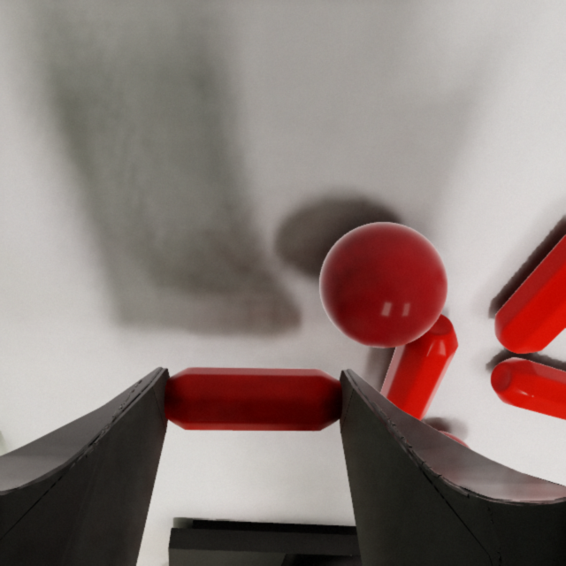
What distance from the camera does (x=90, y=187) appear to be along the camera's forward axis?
12.9cm

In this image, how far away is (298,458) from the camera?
0.23m

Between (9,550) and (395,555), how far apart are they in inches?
2.62

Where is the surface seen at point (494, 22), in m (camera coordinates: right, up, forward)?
(0.045, 0.056, 0.103)

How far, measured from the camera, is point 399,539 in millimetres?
90

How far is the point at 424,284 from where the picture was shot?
116 mm

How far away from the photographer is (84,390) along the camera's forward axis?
0.624 feet

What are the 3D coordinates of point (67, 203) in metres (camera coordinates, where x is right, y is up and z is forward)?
(-0.059, 0.022, 0.132)

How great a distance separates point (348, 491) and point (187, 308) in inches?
6.02

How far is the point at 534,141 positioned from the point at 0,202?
141mm

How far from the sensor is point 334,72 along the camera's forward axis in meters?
0.11

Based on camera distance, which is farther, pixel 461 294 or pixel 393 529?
pixel 461 294

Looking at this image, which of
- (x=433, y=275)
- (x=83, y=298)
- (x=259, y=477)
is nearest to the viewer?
(x=433, y=275)

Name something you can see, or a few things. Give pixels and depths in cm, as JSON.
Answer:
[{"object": "red ball", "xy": [361, 287], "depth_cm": 11.6}]

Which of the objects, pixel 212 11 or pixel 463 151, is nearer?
pixel 212 11

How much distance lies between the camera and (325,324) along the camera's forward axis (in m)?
0.17

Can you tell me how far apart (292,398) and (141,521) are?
4.9 cm

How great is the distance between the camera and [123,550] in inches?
4.19
